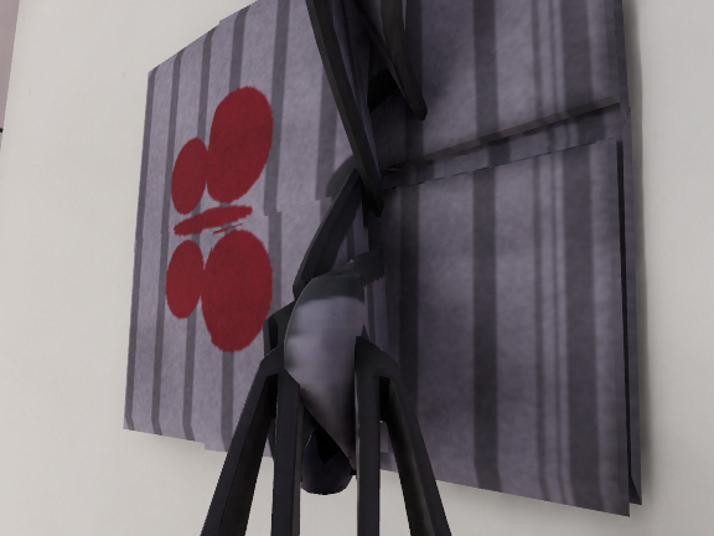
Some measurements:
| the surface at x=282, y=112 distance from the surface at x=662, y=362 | 144 mm |
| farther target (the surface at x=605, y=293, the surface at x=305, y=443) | the surface at x=605, y=293 |
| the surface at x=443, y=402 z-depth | 175 mm |
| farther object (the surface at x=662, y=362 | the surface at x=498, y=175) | the surface at x=498, y=175 |
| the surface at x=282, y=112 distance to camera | 227 mm |
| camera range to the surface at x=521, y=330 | 161 mm |
